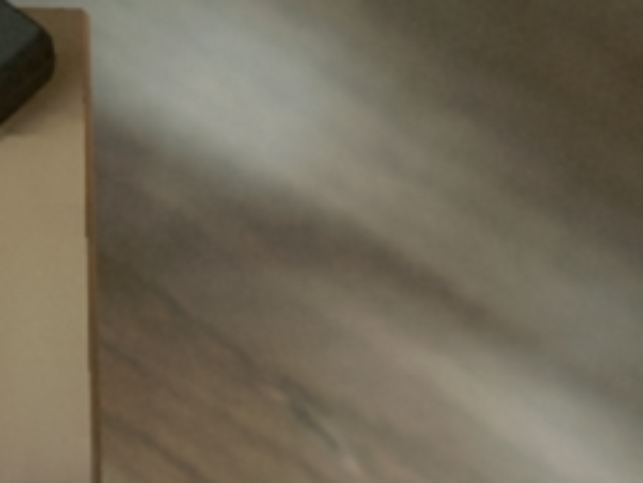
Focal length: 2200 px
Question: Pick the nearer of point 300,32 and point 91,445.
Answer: Point 91,445

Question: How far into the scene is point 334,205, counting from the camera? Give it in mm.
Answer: 251 mm

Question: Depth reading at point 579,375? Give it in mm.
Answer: 241 mm

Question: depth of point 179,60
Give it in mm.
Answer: 258 mm

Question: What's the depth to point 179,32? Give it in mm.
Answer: 258 mm

